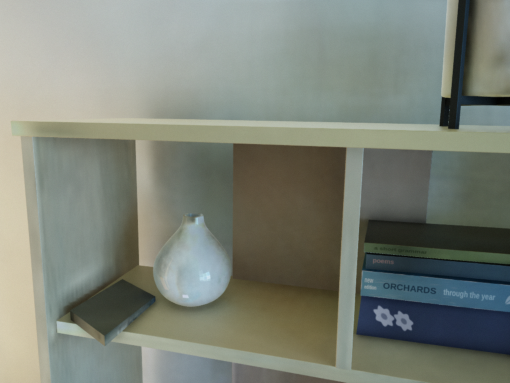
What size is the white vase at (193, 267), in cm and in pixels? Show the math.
True size ≈ 10.9 cm
Opposite edges: (171, 301), (214, 236)
Size in the image = √((214 − 171)² + (301 − 236)²) = 78 px
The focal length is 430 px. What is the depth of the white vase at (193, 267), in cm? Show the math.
Depth = focal length × true size / size in the image = 430 × 10.9 / 78 = 60.1 cm
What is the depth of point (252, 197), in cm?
69.9
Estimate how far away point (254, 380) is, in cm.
75.7
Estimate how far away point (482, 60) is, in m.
0.421
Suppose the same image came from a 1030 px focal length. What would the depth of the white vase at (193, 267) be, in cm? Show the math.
Depth = focal length × true size / size in the image = 1030 × 10.9 / 78 = 143.9 cm
